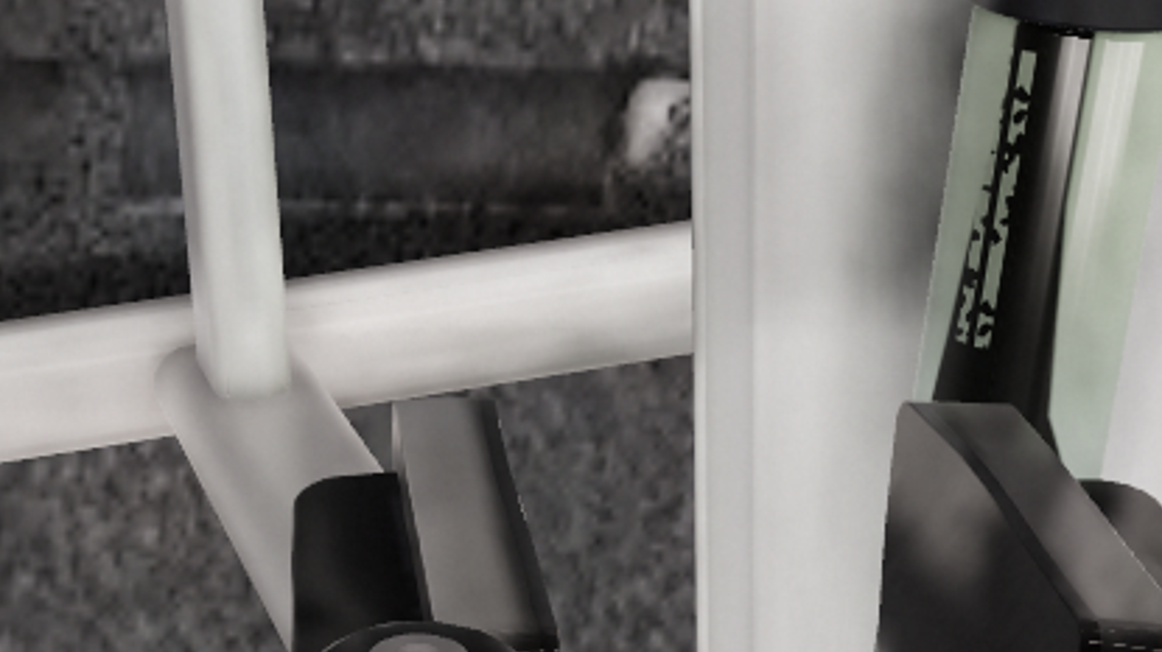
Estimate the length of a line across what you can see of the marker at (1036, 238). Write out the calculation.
Physical size ~ 1.7 cm
Edge pixels: (938, 224), (1142, 255)
Size in pixels = sqrt((1142 - 938)**2 + (255 - 224)**2) = 206 px
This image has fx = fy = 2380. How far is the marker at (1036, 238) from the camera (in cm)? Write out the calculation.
Depth = focal length * physical size / size in pixels = 2380 * 1.7 / 206 = 19.6 cm
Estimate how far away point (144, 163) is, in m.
1.012
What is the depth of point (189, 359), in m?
0.918
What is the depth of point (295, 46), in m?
1.010
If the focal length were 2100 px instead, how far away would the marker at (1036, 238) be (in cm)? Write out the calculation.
Depth = focal length * physical size / size in pixels = 2100 * 1.7 / 206 = 17.3 cm
